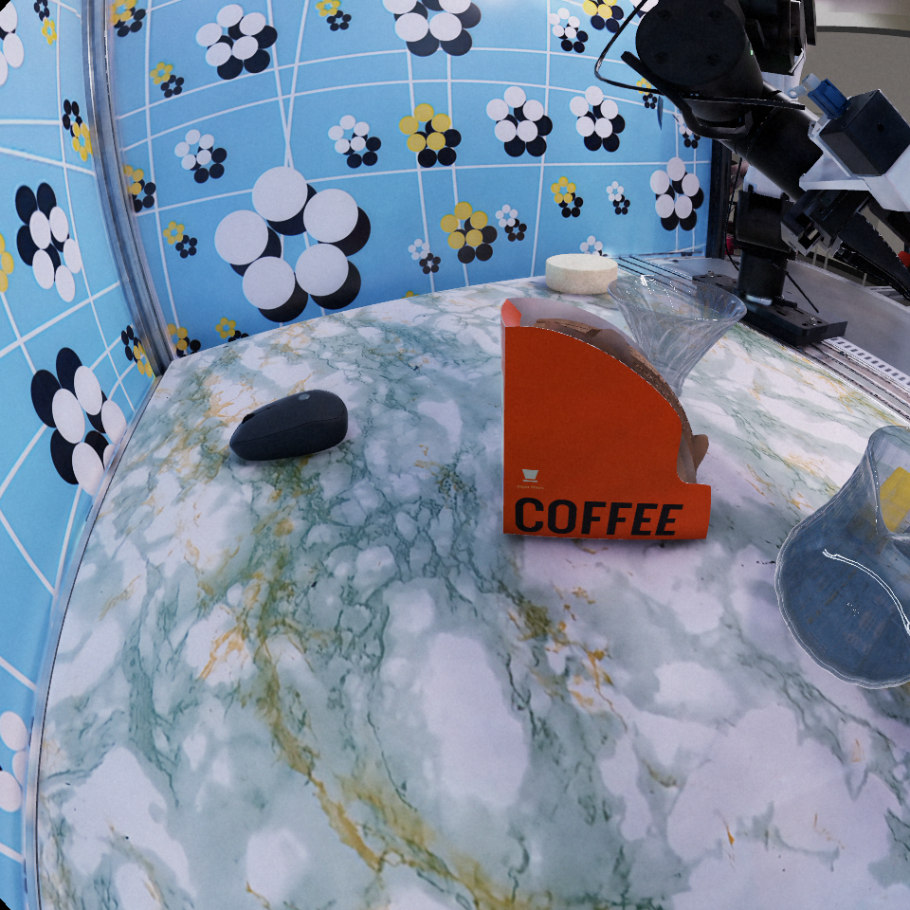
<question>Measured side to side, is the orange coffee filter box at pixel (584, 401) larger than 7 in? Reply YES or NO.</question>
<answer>NO</answer>
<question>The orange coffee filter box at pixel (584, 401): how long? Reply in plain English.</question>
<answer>I make the orange coffee filter box at pixel (584, 401) about 4.7 in.</answer>
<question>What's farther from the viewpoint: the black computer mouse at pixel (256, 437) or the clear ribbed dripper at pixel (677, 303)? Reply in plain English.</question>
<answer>I think the clear ribbed dripper.</answer>
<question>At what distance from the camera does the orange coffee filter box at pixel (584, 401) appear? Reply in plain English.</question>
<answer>It's about 7.8 in away.</answer>
